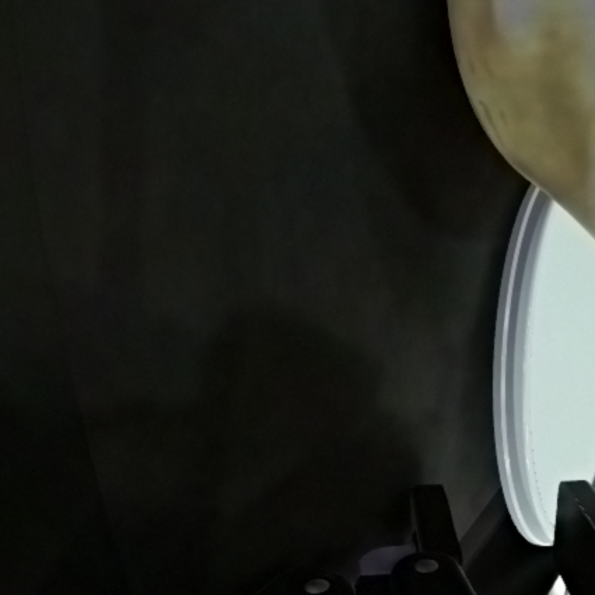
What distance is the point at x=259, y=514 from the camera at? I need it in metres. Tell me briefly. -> Roughly 0.116 metres.
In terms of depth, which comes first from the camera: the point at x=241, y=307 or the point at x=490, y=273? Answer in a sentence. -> It's the point at x=241, y=307.
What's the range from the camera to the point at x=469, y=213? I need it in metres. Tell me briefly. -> 0.163 metres, roughly.
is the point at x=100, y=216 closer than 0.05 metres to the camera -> no
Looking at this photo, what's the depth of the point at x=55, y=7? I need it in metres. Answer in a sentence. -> I'd say 0.071 metres.
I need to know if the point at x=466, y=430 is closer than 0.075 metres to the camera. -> no
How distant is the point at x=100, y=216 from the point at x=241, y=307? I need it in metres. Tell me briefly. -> Around 0.029 metres, point to point.
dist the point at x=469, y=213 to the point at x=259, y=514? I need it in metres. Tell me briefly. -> 0.085 metres
